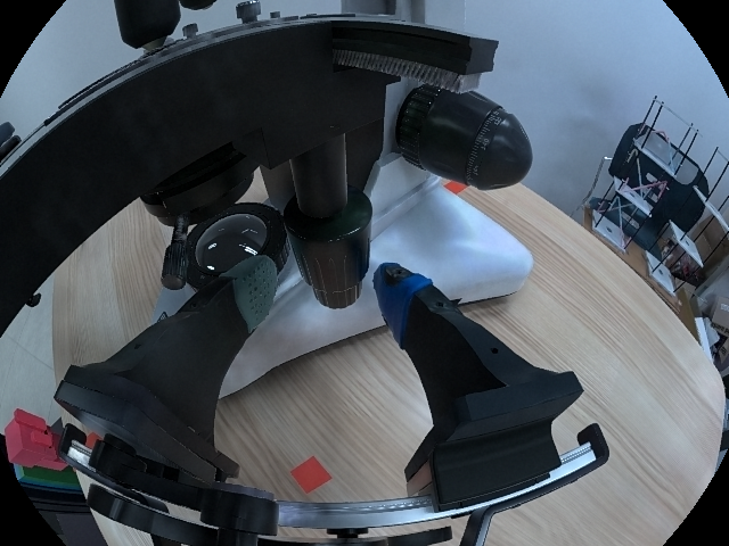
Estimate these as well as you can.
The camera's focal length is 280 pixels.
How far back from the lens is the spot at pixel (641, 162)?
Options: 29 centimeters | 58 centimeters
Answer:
58 centimeters
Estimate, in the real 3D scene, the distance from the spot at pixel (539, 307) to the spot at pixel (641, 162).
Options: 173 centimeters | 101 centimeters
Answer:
101 centimeters
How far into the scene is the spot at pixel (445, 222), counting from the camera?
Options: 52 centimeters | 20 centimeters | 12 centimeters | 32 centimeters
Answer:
20 centimeters
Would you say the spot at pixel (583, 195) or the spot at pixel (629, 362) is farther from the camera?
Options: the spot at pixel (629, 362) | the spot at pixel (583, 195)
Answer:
the spot at pixel (583, 195)
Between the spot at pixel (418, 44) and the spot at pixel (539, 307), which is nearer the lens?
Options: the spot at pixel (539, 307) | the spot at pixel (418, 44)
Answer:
the spot at pixel (418, 44)
